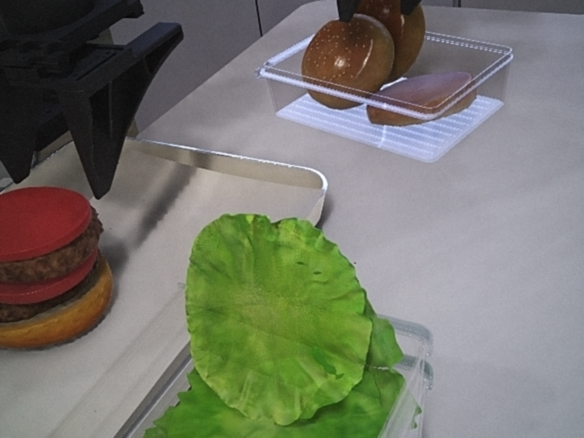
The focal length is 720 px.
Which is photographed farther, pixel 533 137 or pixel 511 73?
pixel 511 73

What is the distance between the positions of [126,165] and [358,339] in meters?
0.328

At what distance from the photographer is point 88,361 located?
444mm

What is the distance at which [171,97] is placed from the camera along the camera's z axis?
1649 millimetres

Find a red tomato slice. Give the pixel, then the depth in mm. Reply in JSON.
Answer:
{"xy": [27, 228], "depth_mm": 446}

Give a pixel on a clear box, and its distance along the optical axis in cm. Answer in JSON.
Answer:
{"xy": [410, 431], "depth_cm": 32.2}

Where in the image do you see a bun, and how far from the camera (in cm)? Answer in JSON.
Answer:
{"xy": [88, 307], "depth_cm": 45.9}

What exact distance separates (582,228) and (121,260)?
1.078 feet

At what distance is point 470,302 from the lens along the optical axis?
452mm

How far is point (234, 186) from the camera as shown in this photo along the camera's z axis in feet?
1.808

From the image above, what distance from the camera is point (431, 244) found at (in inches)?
19.84

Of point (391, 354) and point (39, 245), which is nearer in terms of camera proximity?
point (391, 354)

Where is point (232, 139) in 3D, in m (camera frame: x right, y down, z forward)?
(-0.055, -0.074, 0.664)

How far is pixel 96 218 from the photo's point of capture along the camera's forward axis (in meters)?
0.472

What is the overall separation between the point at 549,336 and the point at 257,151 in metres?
0.313

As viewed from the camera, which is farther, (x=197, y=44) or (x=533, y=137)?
(x=197, y=44)

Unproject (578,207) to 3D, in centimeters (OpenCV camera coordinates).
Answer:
(20.7, -0.8, 51.7)

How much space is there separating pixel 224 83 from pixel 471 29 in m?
0.284

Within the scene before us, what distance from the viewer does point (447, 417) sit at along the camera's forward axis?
0.383m

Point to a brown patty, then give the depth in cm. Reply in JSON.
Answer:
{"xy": [40, 269], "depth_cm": 43.3}

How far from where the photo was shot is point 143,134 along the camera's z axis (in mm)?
693

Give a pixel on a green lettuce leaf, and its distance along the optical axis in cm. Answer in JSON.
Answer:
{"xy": [246, 277], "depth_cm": 35.9}
